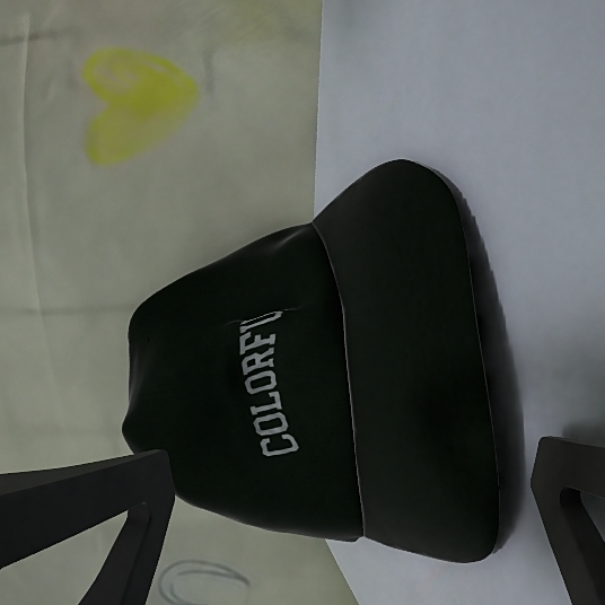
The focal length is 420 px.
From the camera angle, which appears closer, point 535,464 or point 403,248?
point 535,464

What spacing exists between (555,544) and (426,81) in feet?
0.497

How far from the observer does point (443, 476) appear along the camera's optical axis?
4.65 inches

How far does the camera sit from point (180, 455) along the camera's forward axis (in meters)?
0.185

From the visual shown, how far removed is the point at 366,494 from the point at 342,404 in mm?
44

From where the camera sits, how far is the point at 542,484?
3.19 inches

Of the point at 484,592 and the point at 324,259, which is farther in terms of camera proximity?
the point at 324,259

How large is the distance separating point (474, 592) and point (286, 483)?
0.312 ft

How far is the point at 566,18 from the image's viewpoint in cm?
7.4

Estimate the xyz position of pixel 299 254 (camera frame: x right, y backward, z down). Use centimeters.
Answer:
(-0.2, -21.3, -2.4)

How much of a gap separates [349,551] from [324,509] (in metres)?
0.099

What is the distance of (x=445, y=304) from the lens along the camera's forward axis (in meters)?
0.118

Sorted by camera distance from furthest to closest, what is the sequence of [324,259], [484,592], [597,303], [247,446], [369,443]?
[324,259], [247,446], [369,443], [484,592], [597,303]

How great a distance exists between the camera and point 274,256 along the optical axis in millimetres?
220

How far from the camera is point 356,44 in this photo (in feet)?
0.620

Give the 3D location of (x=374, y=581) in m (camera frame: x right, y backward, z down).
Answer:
(0.041, -0.212, 0.167)

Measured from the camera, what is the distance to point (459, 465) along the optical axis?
11.0cm
